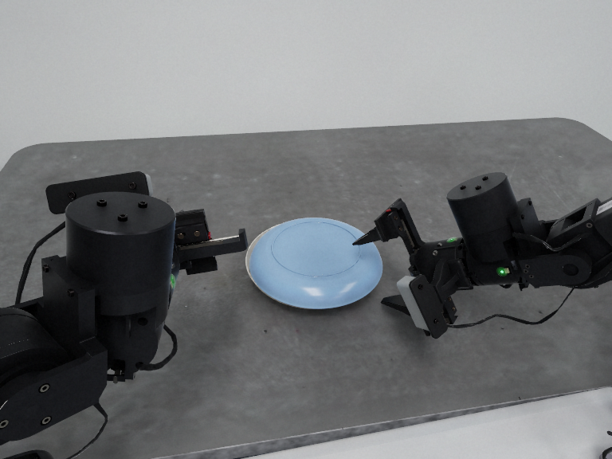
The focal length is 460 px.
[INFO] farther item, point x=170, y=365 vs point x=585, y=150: point x=585, y=150
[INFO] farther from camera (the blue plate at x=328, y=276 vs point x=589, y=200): point x=589, y=200
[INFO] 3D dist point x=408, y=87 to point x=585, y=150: 438 millimeters
